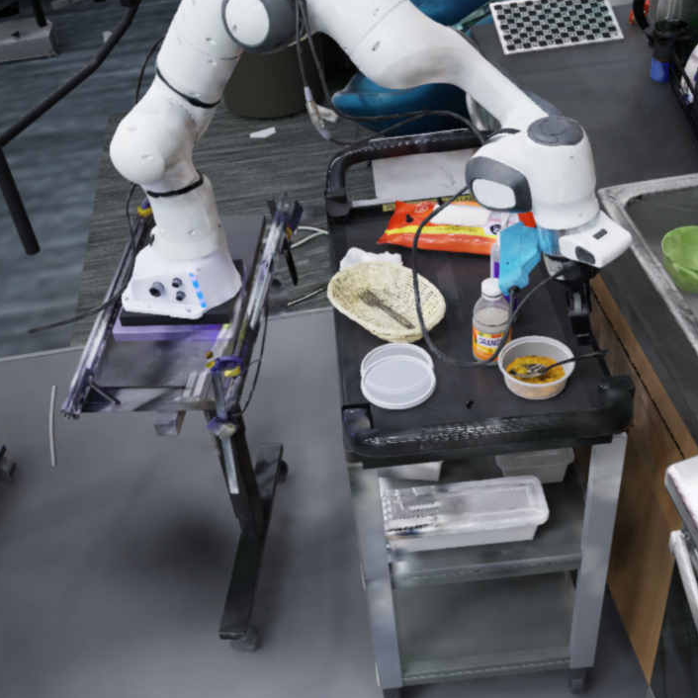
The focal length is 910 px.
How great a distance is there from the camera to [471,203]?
1.78 m

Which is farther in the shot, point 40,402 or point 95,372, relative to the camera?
point 40,402

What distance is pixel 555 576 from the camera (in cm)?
194.2

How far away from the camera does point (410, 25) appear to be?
119.5 centimetres

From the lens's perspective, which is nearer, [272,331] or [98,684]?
[98,684]

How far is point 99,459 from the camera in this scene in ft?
8.37

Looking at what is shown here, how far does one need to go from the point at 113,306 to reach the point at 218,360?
0.40 meters

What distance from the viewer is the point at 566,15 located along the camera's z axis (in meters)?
2.34

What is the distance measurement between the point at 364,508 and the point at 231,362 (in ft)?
1.03

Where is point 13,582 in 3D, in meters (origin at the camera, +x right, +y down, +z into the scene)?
(-0.832, 0.580, 2.259)

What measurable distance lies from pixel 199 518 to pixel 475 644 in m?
0.84

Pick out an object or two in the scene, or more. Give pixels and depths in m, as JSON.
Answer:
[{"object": "wicker basket", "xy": [398, 334], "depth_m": 1.484}, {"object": "spoon", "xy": [540, 368], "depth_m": 1.444}, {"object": "translucent plastic lid", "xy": [388, 386], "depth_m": 1.455}, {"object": "rectangular container", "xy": [449, 520], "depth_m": 1.559}, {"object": "clear plastic tub", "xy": [515, 351], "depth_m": 1.469}]

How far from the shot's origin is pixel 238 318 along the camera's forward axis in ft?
5.60

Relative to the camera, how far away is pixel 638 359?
157.6 centimetres

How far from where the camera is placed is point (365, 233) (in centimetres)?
181.5

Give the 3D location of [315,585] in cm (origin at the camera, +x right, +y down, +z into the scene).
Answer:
(-7.9, 56.4, 216.5)

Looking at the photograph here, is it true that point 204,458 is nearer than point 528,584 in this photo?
No

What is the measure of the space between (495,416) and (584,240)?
32.4cm
